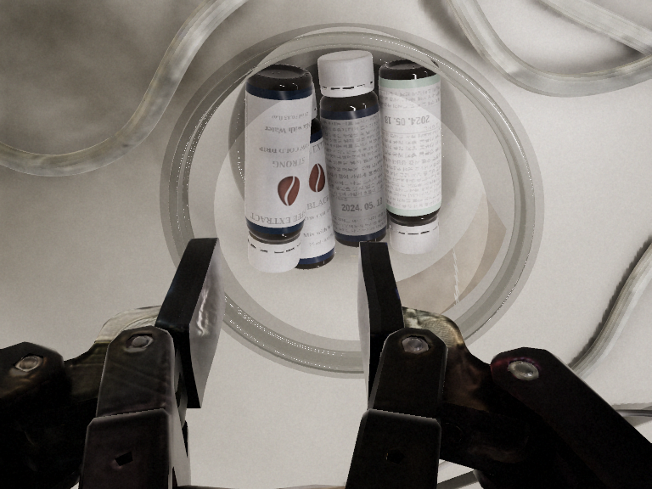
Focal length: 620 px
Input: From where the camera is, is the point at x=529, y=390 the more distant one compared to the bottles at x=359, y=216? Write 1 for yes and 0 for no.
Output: 0
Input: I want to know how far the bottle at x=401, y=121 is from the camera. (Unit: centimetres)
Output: The depth is 24.0 centimetres.
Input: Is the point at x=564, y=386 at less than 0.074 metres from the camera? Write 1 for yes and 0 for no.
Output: 0
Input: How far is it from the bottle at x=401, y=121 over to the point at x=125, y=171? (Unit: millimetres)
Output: approx 128 millimetres
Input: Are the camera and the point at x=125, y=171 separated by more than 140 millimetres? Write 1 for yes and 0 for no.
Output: 1
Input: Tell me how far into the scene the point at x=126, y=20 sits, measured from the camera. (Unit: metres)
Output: Looks like 0.251 metres.
